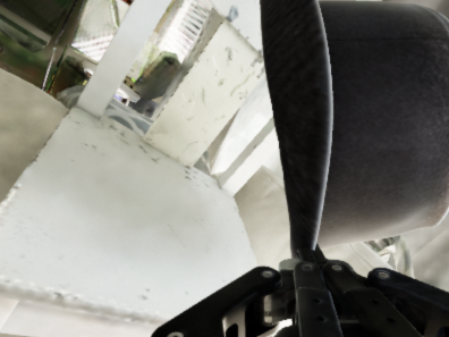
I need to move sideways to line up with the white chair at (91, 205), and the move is 17 cm to the left.
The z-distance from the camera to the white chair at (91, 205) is 24 cm.
